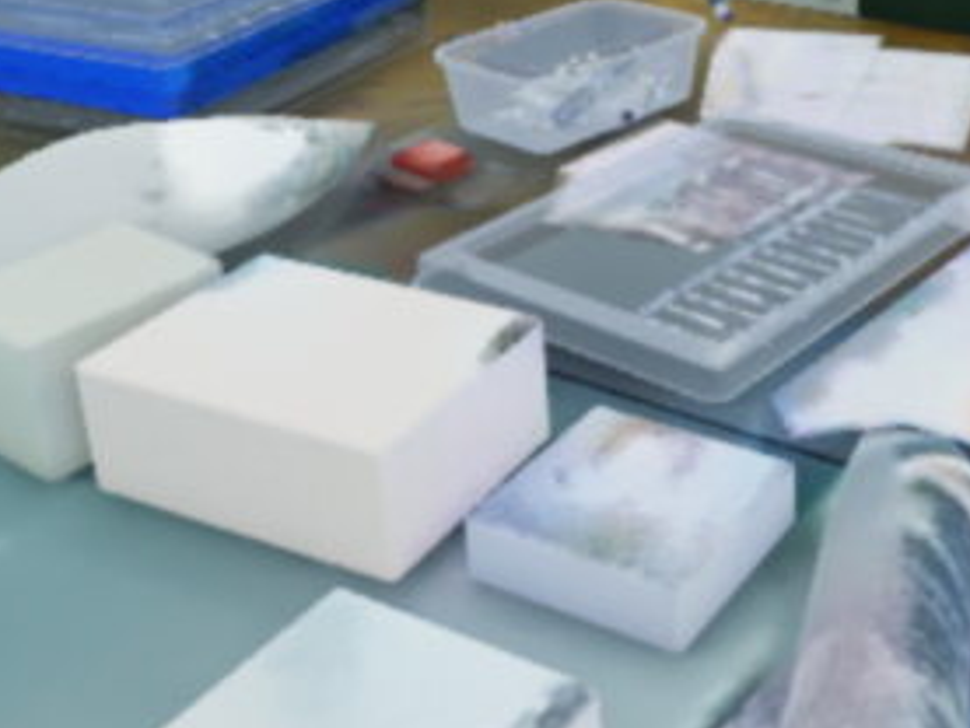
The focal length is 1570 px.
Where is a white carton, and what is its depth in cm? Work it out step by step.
Position in the image: (250, 428)
Endpoints: (80, 361), (521, 461)
Span in the image = sqrt((521 - 80)^2 + (461 - 361)^2) = 452 px
Real span ≈ 20.3 cm
Distance = focal length * real span / span in the image = 1570 * 20.3 / 452 = 70.5 cm
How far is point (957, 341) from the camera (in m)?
0.84
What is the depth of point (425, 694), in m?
0.52
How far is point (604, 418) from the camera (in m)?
0.73
